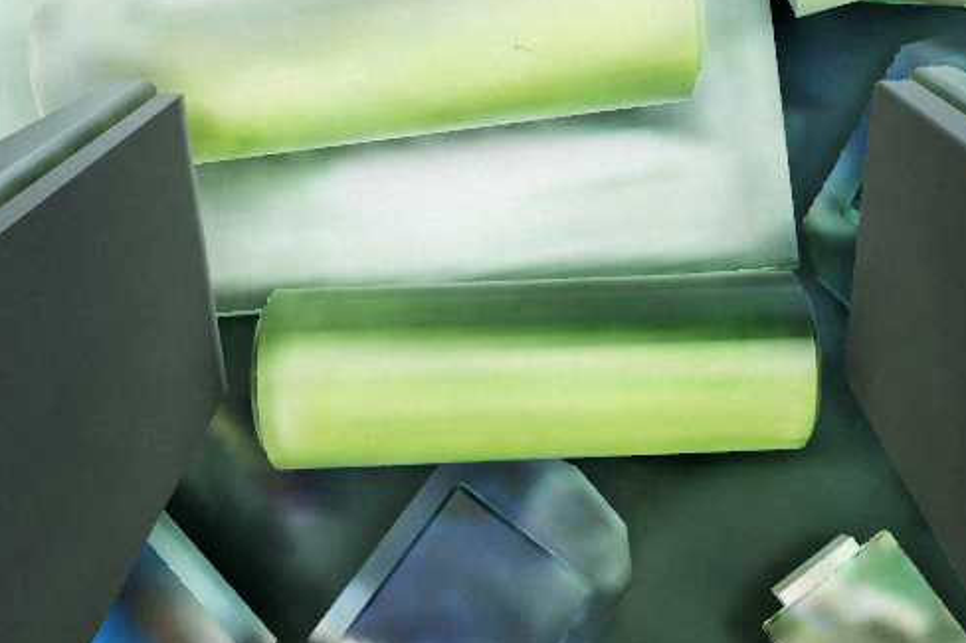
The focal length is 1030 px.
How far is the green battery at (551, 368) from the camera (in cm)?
8.9
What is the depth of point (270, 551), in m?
0.101
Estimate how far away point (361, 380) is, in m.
0.089
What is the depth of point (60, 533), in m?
0.062
